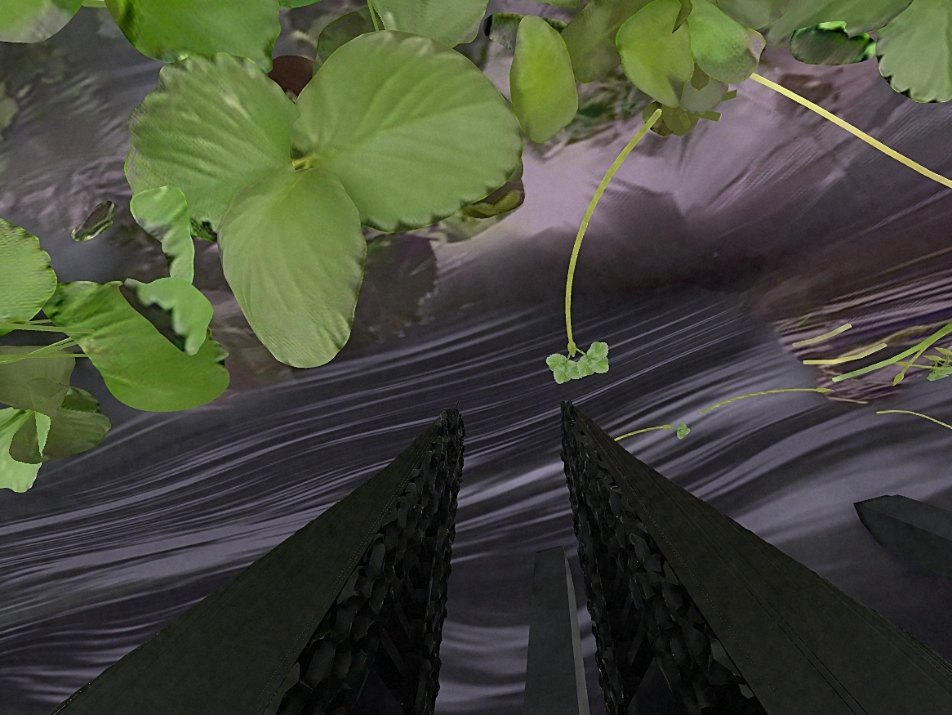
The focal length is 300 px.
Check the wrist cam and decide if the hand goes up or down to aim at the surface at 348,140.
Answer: Up
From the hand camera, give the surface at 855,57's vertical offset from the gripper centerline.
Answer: Up 0.126 metres
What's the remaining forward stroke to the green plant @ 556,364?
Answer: Around 0.129 metres
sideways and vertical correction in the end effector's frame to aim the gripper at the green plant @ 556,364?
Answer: Right 0.038 metres / down 0.063 metres
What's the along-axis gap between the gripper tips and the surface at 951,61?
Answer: Around 0.116 metres
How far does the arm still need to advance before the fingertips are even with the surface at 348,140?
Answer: Around 0.061 metres
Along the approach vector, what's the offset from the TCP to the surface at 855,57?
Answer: Around 0.138 metres
